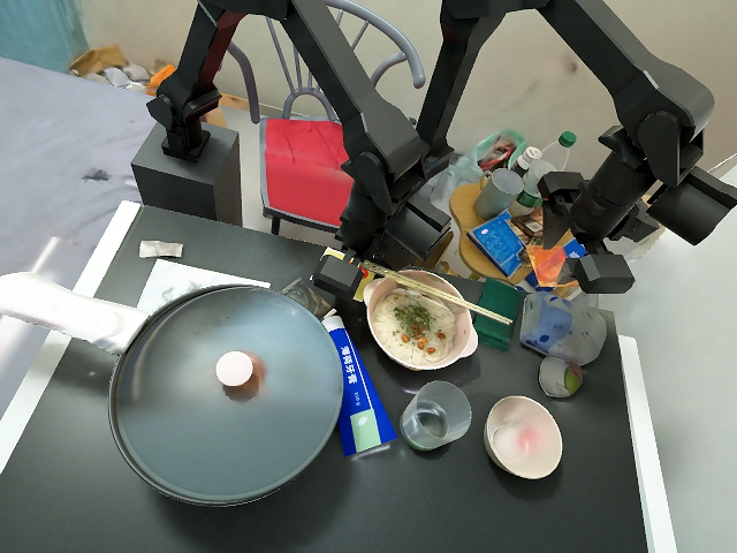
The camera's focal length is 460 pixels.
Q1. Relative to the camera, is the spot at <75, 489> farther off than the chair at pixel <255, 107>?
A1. Nope.

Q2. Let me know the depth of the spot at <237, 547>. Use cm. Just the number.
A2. 52.7

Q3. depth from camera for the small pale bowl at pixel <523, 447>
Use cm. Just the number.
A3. 65.4

